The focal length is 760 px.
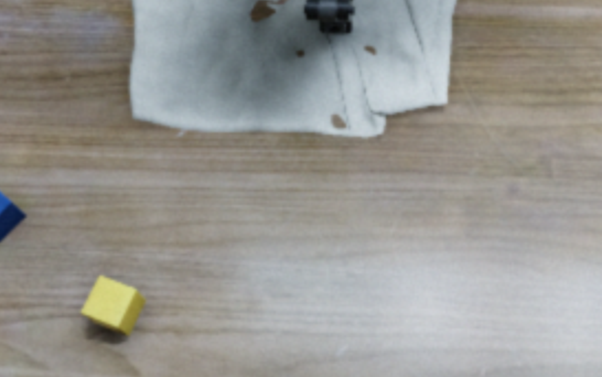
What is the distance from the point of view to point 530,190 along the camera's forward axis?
48.2 centimetres

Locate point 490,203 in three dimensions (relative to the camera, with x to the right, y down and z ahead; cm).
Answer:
(12.1, 1.0, 48.0)

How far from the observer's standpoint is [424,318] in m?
0.454

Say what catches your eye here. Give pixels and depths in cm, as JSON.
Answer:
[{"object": "yellow cube", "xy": [120, 305], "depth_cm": 44.4}]

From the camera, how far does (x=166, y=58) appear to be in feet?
1.745

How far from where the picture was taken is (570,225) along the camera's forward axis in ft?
1.546

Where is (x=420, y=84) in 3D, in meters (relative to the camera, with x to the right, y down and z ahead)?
(0.080, -0.069, 0.510)

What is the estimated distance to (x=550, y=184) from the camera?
1.585 ft

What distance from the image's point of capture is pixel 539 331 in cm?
44.6

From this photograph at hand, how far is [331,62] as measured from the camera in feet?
1.721

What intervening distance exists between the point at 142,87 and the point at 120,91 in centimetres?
1.9

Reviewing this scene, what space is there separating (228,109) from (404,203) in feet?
0.444

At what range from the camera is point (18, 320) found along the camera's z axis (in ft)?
1.542
